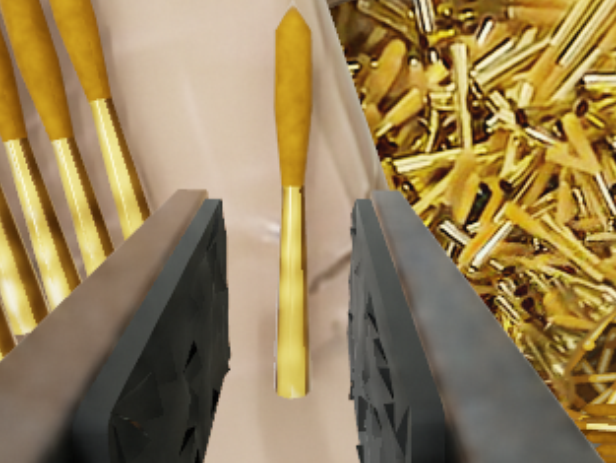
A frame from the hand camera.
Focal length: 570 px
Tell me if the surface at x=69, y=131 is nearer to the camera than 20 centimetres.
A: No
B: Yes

B

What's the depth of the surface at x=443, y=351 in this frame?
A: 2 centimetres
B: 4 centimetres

B

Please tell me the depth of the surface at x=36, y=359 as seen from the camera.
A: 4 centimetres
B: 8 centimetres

A

